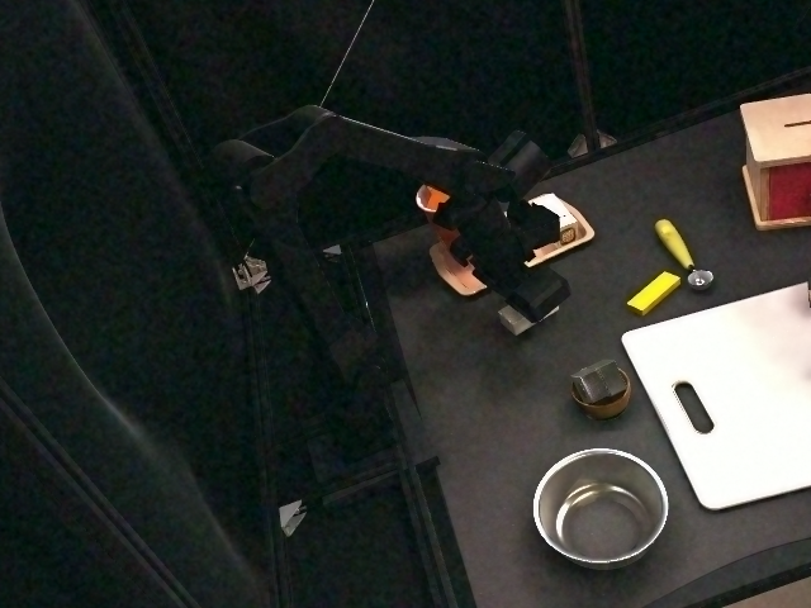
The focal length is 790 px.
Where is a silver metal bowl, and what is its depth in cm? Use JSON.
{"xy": [632, 474], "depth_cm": 80.3}
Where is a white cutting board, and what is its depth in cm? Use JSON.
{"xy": [757, 389], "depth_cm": 86.3}
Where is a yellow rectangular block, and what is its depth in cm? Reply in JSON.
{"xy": [646, 294], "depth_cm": 101.4}
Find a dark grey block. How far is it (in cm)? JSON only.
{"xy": [593, 393], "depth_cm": 87.2}
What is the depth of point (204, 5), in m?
1.048
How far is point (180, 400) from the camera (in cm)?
90.6
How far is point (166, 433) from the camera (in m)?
0.817
